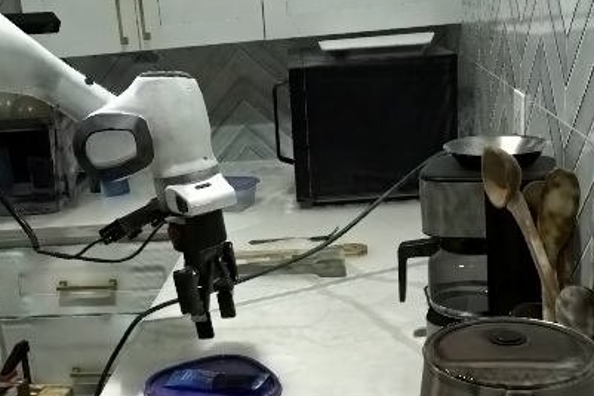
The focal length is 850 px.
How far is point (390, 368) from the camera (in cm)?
114.9
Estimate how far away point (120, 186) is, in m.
2.295
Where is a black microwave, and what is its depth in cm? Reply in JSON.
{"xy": [350, 101], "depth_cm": 188.4}
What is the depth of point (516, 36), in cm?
142.0
